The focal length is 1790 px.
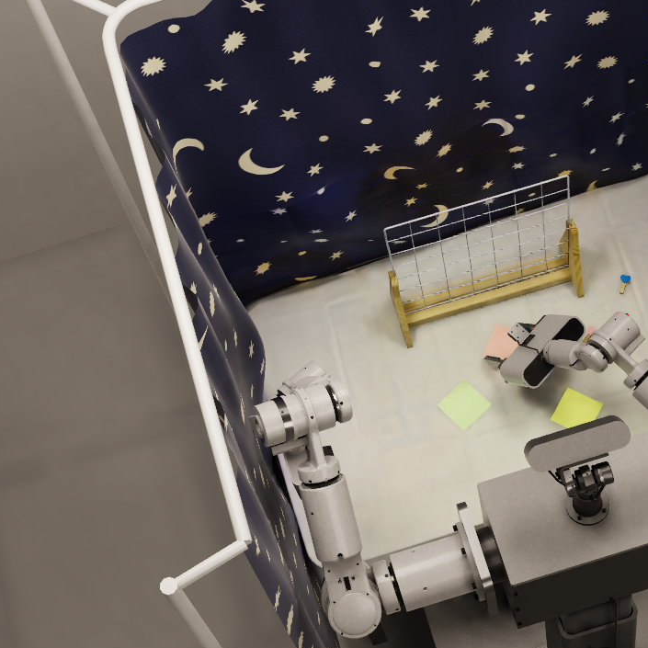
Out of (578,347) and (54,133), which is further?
(54,133)

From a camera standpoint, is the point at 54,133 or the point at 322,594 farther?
the point at 54,133

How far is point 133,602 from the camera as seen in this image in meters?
4.18

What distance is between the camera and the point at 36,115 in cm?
413.2

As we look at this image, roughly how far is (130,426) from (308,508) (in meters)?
1.72

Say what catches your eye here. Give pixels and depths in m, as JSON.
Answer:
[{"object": "green sticky note", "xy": [456, 407], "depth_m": 3.483}, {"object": "yellow sticky note", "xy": [586, 410], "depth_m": 3.444}, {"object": "white wire grid rack", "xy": [471, 301], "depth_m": 3.554}]

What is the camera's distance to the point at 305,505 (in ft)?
8.94

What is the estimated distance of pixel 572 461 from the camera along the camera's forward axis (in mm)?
2628

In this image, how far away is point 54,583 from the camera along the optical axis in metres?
4.23

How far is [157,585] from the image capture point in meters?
4.20

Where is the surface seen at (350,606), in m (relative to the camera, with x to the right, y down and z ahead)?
(0.041, 0.436, 2.765)

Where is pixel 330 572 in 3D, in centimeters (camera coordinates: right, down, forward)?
(1.0, 38.2, 275.4)

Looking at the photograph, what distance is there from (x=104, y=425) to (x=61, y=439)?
0.368 feet

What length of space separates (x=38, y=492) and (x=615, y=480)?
1.95 meters

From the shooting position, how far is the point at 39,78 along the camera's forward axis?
13.175ft

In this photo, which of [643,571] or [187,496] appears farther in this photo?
[187,496]

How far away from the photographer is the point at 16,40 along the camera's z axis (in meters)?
3.88

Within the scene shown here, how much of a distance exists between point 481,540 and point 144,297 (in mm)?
1908
